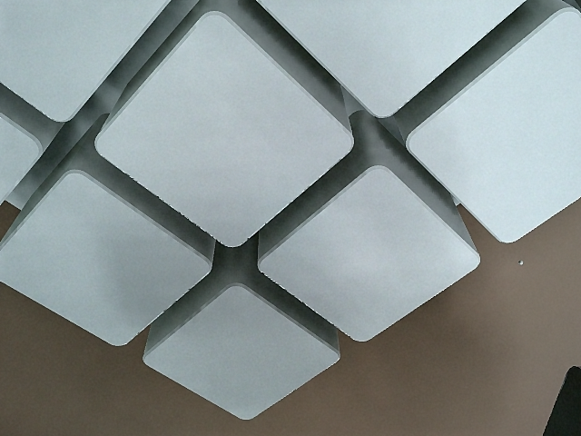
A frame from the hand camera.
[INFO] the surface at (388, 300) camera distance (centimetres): 9.9
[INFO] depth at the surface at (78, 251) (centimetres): 9.2
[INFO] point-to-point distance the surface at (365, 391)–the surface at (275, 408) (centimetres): 2.5
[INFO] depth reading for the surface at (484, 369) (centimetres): 14.9
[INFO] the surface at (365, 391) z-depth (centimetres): 15.3
